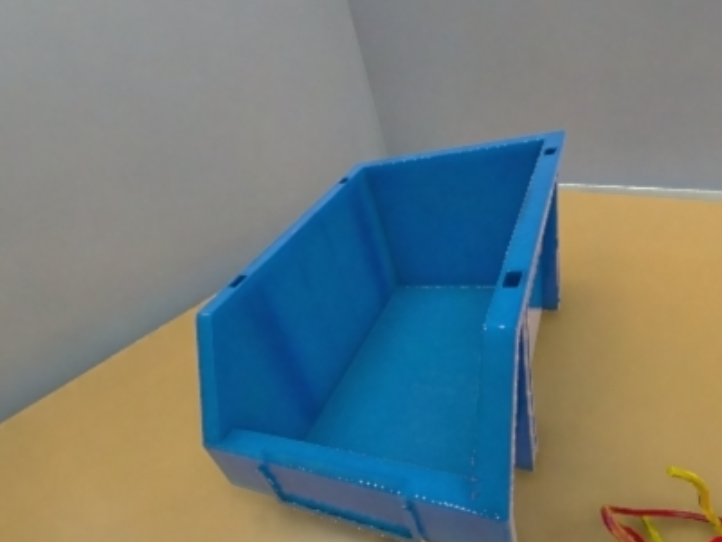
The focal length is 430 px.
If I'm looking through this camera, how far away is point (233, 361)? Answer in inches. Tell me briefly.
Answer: Close to 8.6 inches.
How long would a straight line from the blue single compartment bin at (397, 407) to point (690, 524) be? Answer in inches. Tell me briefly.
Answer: Roughly 6.0 inches in a straight line.
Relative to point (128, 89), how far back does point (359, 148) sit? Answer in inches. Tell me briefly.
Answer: Point (359, 148) sits 7.5 inches further back.
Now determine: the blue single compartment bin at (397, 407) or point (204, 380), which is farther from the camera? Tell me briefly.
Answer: The blue single compartment bin at (397, 407) lies farther out.
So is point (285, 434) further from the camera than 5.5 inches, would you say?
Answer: Yep
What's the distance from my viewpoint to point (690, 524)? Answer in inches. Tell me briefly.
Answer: Somewhere near 6.8 inches.
